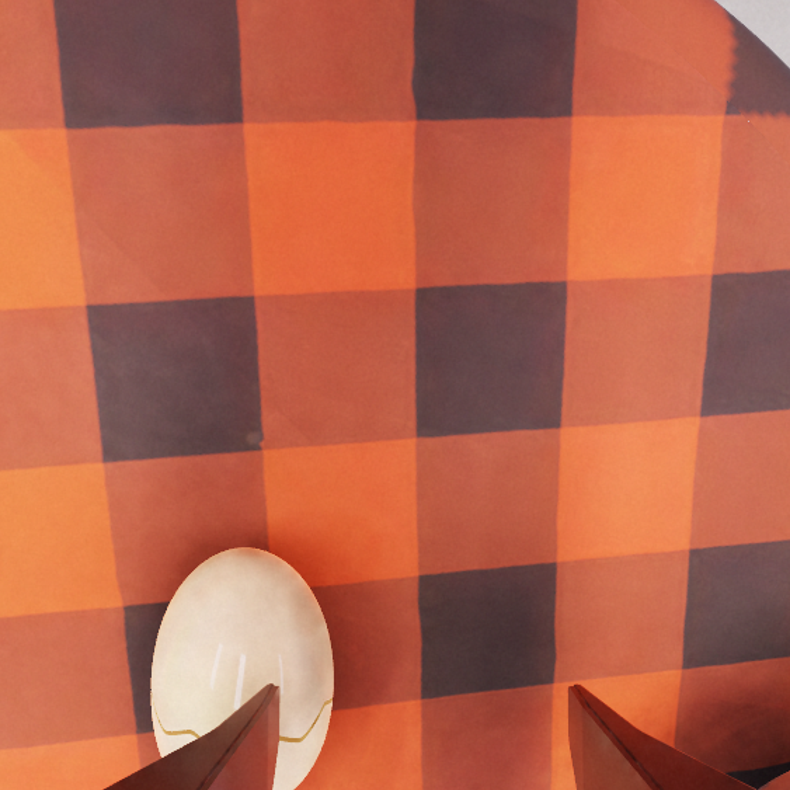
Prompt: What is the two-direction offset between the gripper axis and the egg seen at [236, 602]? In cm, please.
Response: In the end effector's frame, pointing the fingers straight at the egg seen at [236, 602] calls for a shift of 4.2 cm to the left and 2.1 cm up.

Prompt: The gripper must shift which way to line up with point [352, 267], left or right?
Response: The answer is left.

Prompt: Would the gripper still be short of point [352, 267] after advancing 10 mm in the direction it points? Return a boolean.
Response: True

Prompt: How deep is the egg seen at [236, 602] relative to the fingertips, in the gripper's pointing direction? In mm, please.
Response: 11 mm ahead.

